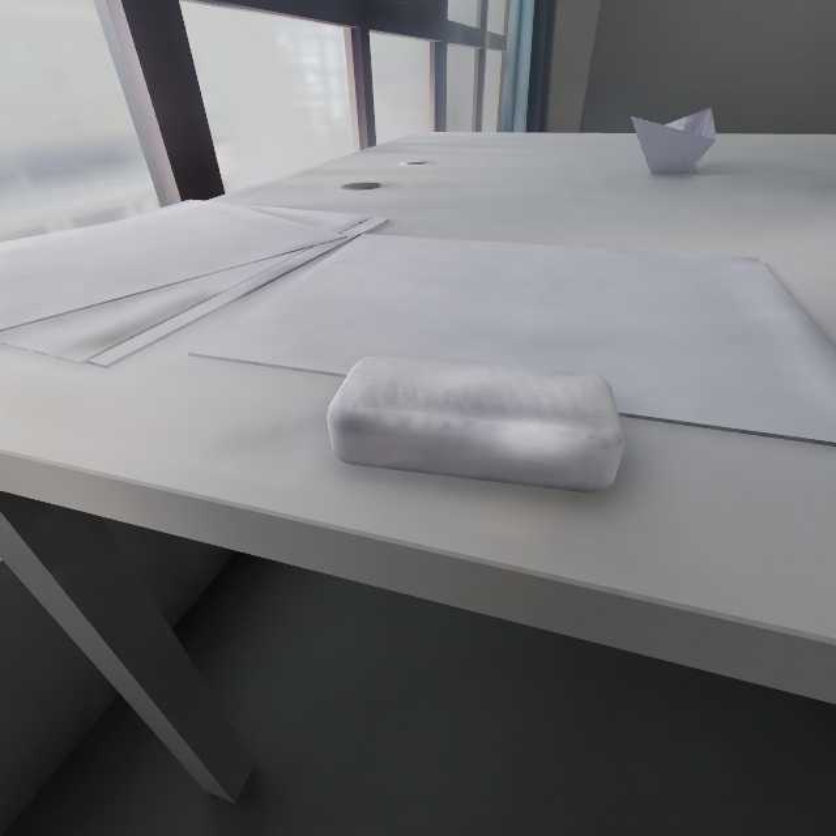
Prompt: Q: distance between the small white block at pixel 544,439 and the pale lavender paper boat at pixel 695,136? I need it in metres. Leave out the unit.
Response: 0.624

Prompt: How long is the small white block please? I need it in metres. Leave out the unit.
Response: 0.089

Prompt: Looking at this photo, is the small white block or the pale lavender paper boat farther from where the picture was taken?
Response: pale lavender paper boat

